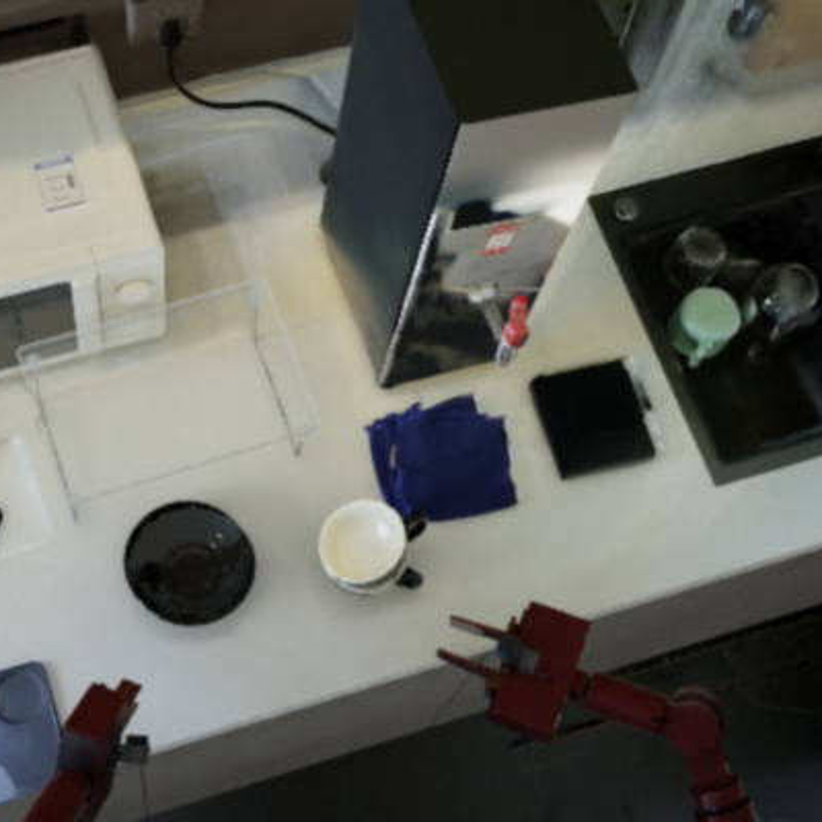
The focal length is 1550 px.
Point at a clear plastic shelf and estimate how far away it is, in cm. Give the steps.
Pixel: (144, 428)
Endpoints: (43, 436), (295, 359)
Apparent span = √((295 − 43)² + (436 − 359)²) = 264 px
Actual span ≈ 31.6 cm
Depth = focal length × actual span / apparent span = 1550 × 31.6 / 264 = 185.5 cm
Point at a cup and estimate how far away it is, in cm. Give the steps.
Pixel: (375, 543)
Endpoints: (342, 581), (387, 505)
Apparent span = √((387 − 342)² + (581 − 505)²) = 88 px
Actual span ≈ 10.6 cm
Depth = focal length × actual span / apparent span = 1550 × 10.6 / 88 = 186.7 cm
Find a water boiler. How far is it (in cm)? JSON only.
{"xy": [412, 188], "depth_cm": 162.8}
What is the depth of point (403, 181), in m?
1.651
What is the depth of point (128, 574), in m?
1.856
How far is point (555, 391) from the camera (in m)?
2.005
